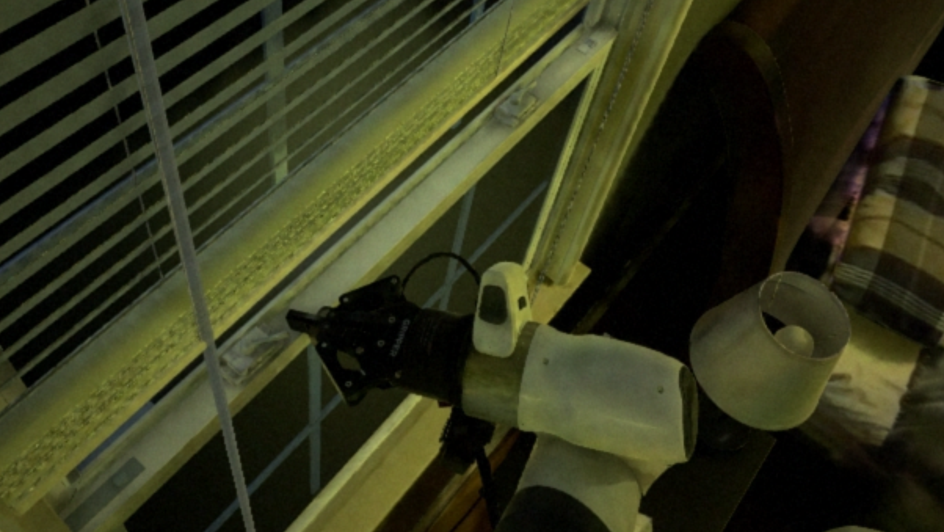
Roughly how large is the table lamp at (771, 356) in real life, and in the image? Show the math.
Physical size: about 24.7 cm
Edges: (704, 390), (848, 318)
Size in the image = sqrt((848 - 704)^2 + (390 - 318)^2) = 161 px
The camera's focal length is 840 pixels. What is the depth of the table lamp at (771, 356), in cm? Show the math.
Depth = focal length * physical size / size in the image = 840 * 24.7 / 161 = 128.9 cm
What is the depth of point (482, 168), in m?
0.94
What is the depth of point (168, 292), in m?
0.47
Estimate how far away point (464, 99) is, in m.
0.63
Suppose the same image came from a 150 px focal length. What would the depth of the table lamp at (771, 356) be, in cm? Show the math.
Depth = focal length * physical size / size in the image = 150 * 24.7 / 161 = 23.0 cm
